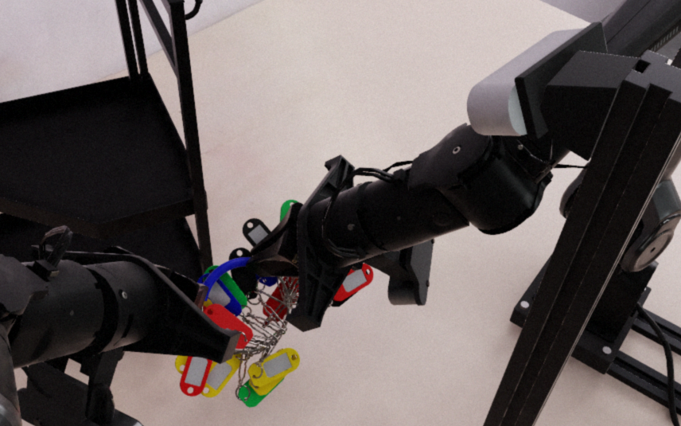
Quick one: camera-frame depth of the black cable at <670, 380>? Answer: approximately 738 mm
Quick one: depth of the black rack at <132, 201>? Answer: approximately 694 mm
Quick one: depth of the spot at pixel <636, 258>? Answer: approximately 676 mm
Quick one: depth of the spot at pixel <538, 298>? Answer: approximately 414 mm
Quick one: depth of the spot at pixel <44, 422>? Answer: approximately 476 mm
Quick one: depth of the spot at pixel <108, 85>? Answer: approximately 793 mm
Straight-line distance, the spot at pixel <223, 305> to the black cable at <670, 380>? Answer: approximately 456 mm
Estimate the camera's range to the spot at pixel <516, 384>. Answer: approximately 473 mm
